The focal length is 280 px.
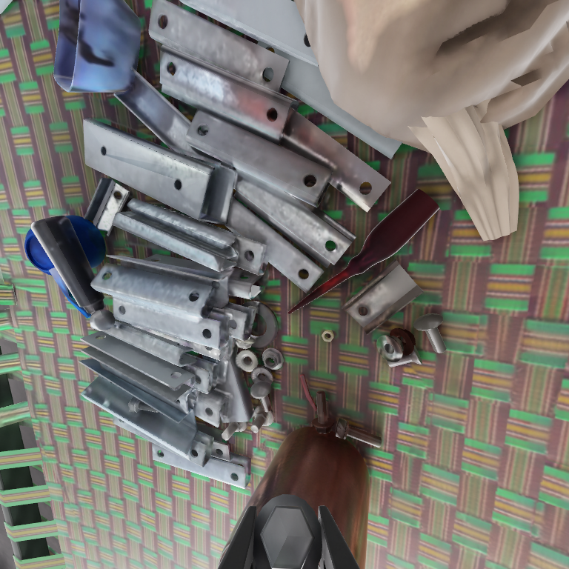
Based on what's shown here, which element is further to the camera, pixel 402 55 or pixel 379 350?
pixel 379 350

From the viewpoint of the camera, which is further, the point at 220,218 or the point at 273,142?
the point at 220,218

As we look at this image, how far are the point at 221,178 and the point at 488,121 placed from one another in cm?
21.5

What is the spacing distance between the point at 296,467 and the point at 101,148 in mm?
395

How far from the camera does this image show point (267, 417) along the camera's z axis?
333 millimetres

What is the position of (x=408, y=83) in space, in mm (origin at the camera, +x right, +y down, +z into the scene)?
(48, -78, 108)

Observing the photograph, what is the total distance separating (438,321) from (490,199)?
0.101 meters

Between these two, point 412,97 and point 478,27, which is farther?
point 412,97

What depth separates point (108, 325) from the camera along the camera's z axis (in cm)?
31.5

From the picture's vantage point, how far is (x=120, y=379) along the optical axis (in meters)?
0.354

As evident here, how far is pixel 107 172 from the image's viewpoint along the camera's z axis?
0.319 meters

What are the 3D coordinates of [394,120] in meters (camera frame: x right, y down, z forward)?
(0.062, -0.093, 0.157)

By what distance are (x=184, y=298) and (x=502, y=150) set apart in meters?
0.288

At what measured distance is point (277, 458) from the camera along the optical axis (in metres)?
0.286

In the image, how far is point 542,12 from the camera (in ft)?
0.283

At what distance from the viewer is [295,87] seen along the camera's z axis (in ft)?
0.791

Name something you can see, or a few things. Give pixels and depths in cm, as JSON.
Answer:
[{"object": "blue container", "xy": [101, 30], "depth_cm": 23.8}, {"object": "loose bolt", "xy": [321, 421], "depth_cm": 30.2}, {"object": "small bracket", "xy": [373, 296], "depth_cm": 26.9}]

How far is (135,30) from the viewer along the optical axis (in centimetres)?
27.0
